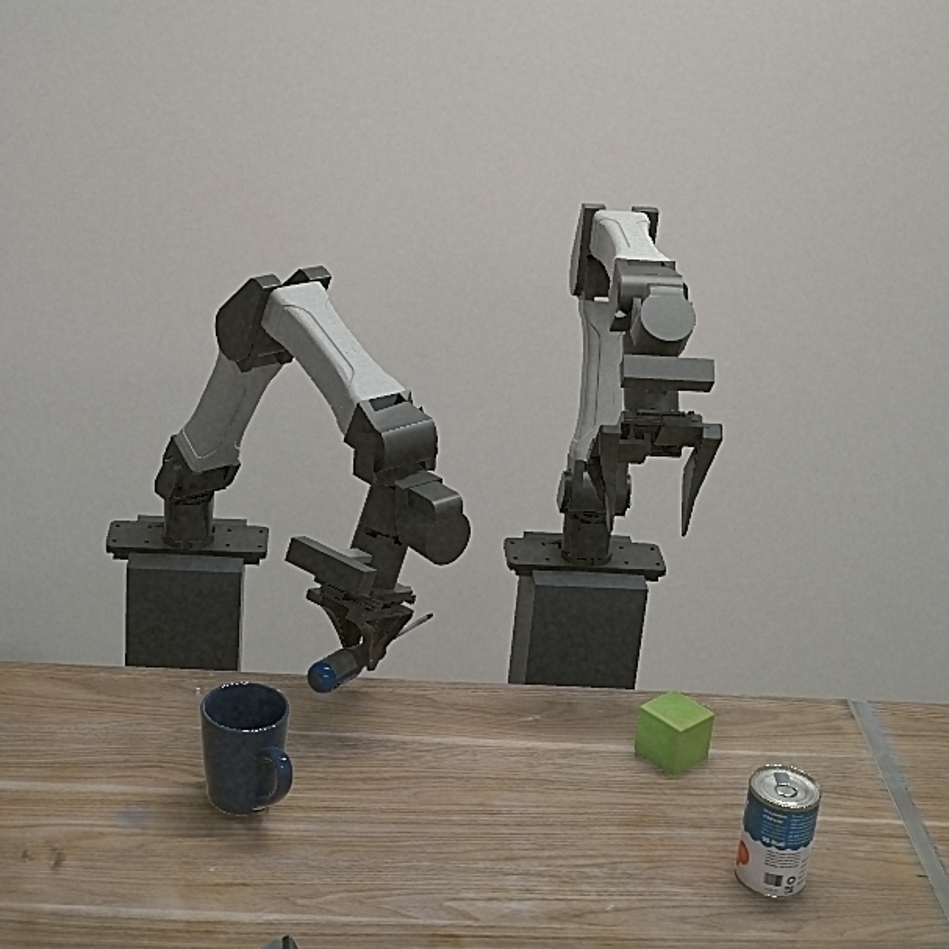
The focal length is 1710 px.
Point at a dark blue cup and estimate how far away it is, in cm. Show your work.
Location: (239, 774)
Endpoints: (244, 681), (248, 814)
Size in the image = √((248 − 244)² + (814 − 681)²) = 133 px
Real size ≈ 12.4 cm
Distance from the camera = focal length × real size / size in the image = 1710 × 12.4 / 133 = 159.4 cm
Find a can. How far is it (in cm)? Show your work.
Location: (776, 854)
Endpoints: (764, 897), (789, 766)
Size in the image = √((789 − 764)² + (897 − 766)²) = 133 px
Real size ≈ 12.0 cm
Distance from the camera = focal length × real size / size in the image = 1710 × 12.0 / 133 = 154.3 cm
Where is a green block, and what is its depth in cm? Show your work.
Location: (676, 738)
Endpoints: (639, 712), (708, 753)
Size in the image = √((708 − 639)² + (753 − 712)²) = 80 px
Real size ≈ 8.4 cm
Distance from the camera = focal length × real size / size in the image = 1710 × 8.4 / 80 = 179.6 cm
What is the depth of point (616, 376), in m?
2.068
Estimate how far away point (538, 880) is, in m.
1.572
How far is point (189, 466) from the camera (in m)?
2.027
